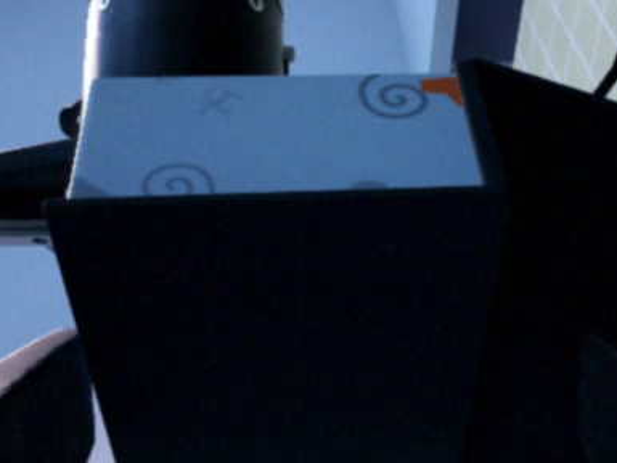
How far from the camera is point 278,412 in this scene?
0.165 m

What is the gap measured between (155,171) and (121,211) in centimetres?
1.0

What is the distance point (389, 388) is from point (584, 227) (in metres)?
0.046

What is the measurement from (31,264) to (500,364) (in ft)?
3.556

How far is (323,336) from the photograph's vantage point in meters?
0.151

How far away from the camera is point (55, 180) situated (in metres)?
0.235

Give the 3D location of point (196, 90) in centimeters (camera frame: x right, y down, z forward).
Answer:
(-1.9, -2.3, 15.1)

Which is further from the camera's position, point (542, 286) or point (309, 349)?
point (542, 286)

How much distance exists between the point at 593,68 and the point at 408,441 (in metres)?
0.478

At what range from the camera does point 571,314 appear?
17.9 centimetres

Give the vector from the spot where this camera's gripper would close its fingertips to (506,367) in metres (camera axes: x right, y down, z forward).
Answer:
(0.038, 0.001, 0.024)

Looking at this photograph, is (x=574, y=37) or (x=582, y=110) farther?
(x=574, y=37)

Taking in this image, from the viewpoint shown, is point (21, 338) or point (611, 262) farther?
point (21, 338)

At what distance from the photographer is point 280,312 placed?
14.6cm

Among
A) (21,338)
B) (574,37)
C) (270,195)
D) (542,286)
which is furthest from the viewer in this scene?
(21,338)

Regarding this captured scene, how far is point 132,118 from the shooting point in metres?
0.146

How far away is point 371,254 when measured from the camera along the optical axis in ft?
0.452

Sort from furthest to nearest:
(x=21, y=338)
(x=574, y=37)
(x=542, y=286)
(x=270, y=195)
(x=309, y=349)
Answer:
(x=21, y=338) > (x=574, y=37) > (x=542, y=286) > (x=309, y=349) > (x=270, y=195)

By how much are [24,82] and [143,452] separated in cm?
147.8

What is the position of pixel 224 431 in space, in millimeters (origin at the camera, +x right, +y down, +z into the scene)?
(-16, 37, 169)

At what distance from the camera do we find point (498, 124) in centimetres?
16.0

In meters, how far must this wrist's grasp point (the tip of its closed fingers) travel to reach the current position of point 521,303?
0.042

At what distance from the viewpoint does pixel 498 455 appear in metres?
0.220

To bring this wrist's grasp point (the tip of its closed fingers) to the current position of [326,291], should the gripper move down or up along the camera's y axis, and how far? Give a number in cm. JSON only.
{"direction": "up", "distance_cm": 1.9}

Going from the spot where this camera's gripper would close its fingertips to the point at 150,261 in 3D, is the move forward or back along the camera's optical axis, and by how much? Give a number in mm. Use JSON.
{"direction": "back", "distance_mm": 38}

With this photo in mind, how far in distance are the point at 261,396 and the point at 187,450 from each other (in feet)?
0.072

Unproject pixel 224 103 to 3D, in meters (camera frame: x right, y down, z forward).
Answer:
(-0.014, -0.021, 0.149)
